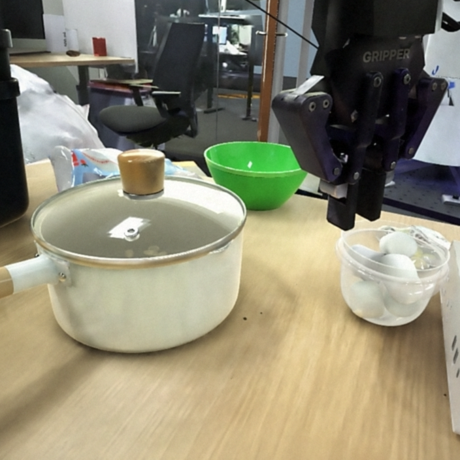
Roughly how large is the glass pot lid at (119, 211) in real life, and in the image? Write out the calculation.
Actual span ≈ 17.1 cm
Endpoints: (30, 221), (239, 198)
Span in pixels = √((239 - 30)² + (221 - 198)²) = 210 px
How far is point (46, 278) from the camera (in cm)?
26.1
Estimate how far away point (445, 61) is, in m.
0.628
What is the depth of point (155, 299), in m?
0.265
